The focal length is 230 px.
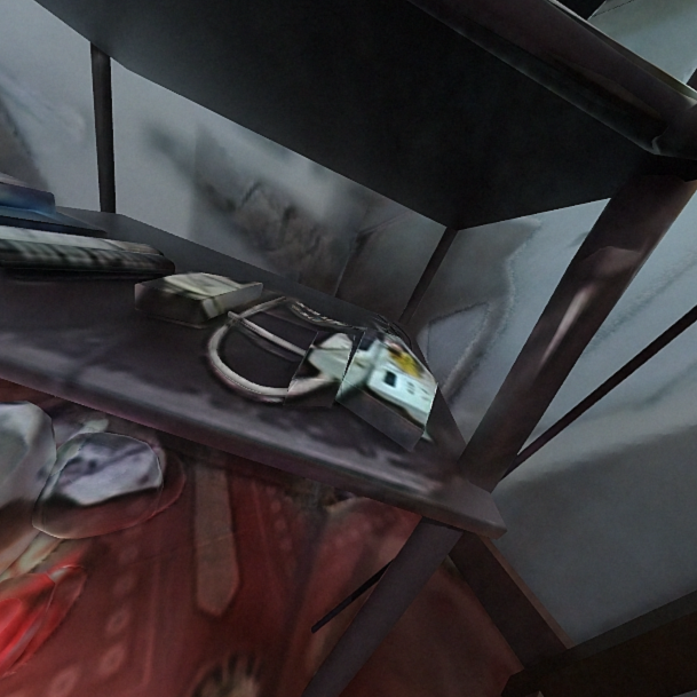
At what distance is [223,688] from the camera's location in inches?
11.00

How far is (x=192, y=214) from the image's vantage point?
2.373 ft

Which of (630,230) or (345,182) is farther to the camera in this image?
(345,182)

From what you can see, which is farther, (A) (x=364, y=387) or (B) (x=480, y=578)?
(B) (x=480, y=578)

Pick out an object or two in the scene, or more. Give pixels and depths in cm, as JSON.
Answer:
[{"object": "adapter", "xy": [202, 292], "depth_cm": 23.7}, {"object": "flat slab", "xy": [85, 240], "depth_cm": 26.1}, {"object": "white power strip", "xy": [371, 380], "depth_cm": 21.4}, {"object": "dark flat block", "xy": [52, 256], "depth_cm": 21.1}]

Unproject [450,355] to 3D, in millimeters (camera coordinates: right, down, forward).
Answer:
(271, 20, 608)

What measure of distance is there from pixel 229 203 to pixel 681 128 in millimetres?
912

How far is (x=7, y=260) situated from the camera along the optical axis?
0.189m

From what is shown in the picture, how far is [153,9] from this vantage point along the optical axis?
0.681 feet

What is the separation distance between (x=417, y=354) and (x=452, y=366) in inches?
9.85

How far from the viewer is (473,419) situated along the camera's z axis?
0.546 m

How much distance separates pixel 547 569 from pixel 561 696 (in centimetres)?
14.8

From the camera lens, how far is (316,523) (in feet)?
1.610

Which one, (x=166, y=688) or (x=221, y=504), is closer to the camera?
(x=166, y=688)

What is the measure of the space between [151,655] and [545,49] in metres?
0.652

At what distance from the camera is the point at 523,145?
6.44 inches

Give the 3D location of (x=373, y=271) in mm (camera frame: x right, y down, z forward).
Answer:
(100, -293, 896)

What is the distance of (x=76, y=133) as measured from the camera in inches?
21.79
